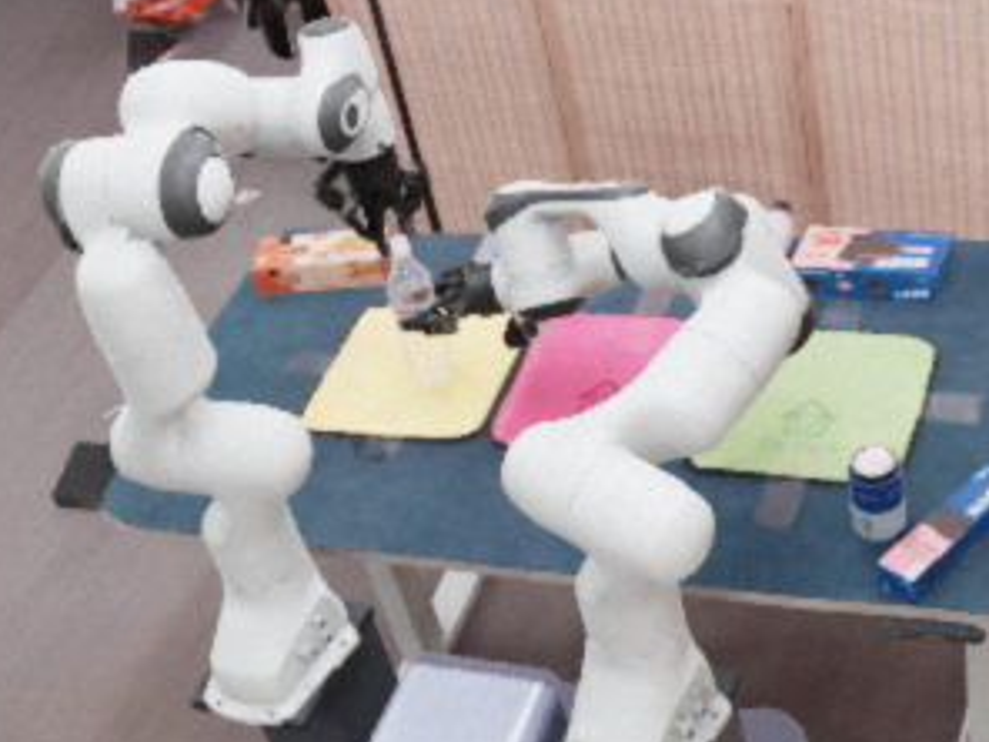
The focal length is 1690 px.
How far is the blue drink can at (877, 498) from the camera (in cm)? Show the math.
Real size ≈ 12.0 cm
Edges: (877, 445), (877, 540)
Size in the image = 540 - 445 = 95 px
Distance = focal length × real size / size in the image = 1690 × 12.0 / 95 = 213.5 cm
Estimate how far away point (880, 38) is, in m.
2.727
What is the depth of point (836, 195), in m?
3.031
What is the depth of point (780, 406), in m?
2.295
